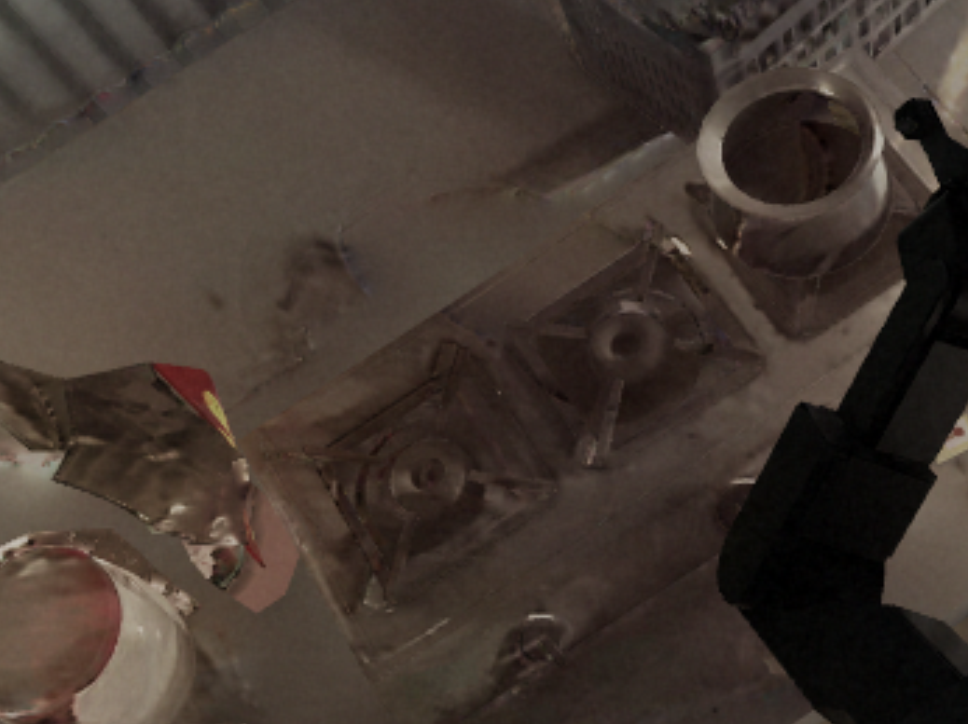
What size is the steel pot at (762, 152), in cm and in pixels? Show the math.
Physical size ≈ 19.8 cm
Opposite edges: (773, 70), (820, 276)
Size in pixels = sqrt((820 - 773)^2 + (276 - 70)^2) = 211 px
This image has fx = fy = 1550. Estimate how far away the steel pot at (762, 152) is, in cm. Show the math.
Depth = focal length * physical size / size in pixels = 1550 * 19.8 / 211 = 145.5 cm
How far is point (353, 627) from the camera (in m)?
1.451
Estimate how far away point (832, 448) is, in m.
1.157
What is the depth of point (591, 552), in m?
1.446
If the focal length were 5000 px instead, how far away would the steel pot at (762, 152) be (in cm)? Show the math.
Depth = focal length * physical size / size in pixels = 5000 * 19.8 / 211 = 469.2 cm
